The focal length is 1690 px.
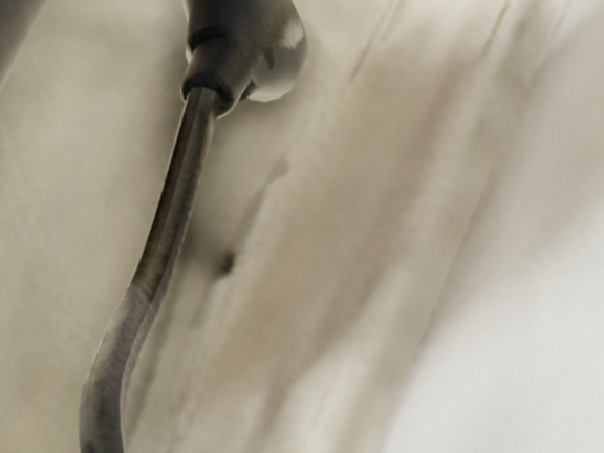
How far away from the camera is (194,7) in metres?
0.342

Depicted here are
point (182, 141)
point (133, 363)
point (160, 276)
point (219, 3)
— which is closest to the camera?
point (133, 363)

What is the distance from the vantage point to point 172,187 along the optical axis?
1.015 feet

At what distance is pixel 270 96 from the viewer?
0.356 metres

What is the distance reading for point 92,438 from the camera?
0.246 meters

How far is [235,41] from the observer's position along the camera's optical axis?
0.333 meters

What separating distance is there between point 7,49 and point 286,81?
0.325ft

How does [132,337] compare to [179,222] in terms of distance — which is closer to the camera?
[132,337]

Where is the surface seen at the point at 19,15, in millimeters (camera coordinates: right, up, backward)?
(-42, 32, -253)

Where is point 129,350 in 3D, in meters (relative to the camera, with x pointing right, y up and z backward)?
(-0.027, -0.020, -0.268)

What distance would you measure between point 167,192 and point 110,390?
6.3cm

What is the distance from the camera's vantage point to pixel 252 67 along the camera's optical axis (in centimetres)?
33.5

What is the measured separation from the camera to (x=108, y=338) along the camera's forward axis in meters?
0.270

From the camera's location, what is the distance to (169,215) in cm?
30.5

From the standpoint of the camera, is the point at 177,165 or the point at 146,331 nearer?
the point at 146,331

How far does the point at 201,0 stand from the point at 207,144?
39mm
